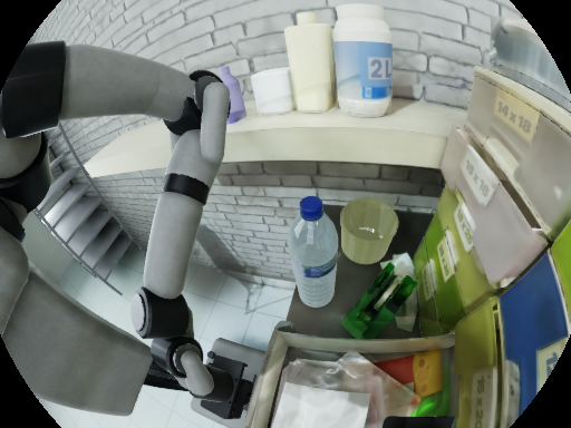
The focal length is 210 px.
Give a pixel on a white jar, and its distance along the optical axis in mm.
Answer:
[370, 55], 278 mm

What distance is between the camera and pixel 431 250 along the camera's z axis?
1.295 ft

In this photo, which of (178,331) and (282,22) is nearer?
(178,331)

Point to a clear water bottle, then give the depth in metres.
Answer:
(319, 244), 0.315 metres

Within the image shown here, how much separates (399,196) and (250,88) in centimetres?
62.4

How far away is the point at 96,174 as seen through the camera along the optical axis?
0.629 meters

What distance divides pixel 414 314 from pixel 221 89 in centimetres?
59.3

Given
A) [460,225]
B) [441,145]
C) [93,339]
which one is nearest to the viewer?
[93,339]

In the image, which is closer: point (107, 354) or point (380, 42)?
point (107, 354)

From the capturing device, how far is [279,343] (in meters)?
0.286

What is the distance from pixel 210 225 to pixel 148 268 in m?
0.977

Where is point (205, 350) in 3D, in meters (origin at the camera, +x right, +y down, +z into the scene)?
(-0.499, 0.856, 1.083)

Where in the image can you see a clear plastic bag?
(366, 383)

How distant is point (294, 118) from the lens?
0.401m

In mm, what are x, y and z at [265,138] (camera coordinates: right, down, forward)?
(-37, -144, 391)

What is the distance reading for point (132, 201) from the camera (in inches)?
48.11

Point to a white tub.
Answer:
(270, 100)

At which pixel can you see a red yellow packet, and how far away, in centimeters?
(409, 369), 24.8 centimeters

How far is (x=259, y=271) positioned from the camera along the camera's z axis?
1384 millimetres

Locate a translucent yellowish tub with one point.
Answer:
(359, 219)

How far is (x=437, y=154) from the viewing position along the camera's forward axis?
318mm

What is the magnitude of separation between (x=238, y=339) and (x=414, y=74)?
1487 mm

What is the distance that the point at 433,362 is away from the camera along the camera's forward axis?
24.2 cm
